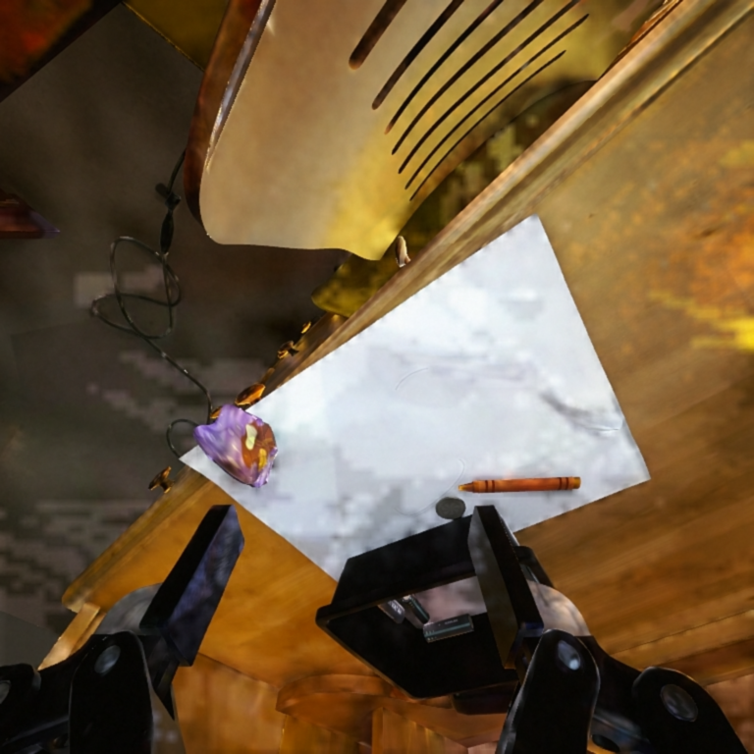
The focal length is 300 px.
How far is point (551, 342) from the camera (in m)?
0.180
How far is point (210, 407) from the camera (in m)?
1.116
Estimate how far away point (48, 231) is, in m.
0.851
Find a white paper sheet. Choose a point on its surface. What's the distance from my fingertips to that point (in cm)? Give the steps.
Where the fingertips would meet: at (357, 495), depth ≈ 12.3 cm
White paper sheet: at (383, 458), depth ≈ 22.4 cm
Ahead = object depth − fingertip depth = 22.4 − 12.3 = 10.1 cm
Right of the fingertips ≈ 1.3 cm
Down from the fingertips ≈ 1.3 cm
Straight-line distance = √(ahead² + right² + down²) = √(10.1² + 1.3² + 1.3²) = 10.3 cm
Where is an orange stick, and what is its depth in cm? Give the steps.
Pixel: (540, 486)
Opposite edges: (458, 487), (581, 482)
Size in pixels = √((581 − 458)² + (487 − 482)²) = 123 px
Physical size ≈ 8.9 cm
Depth = focal length × physical size / size in pixels = 300 × 8.9 / 123 = 21.7 cm
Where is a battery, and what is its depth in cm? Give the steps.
Pixel: (449, 624)
Opposite edges: (424, 634), (472, 621)
Size in pixels = √((472 − 424)² + (634 − 621)²) = 50 px
Physical size ≈ 5.1 cm
Depth = focal length × physical size / size in pixels = 300 × 5.1 / 50 = 30.6 cm
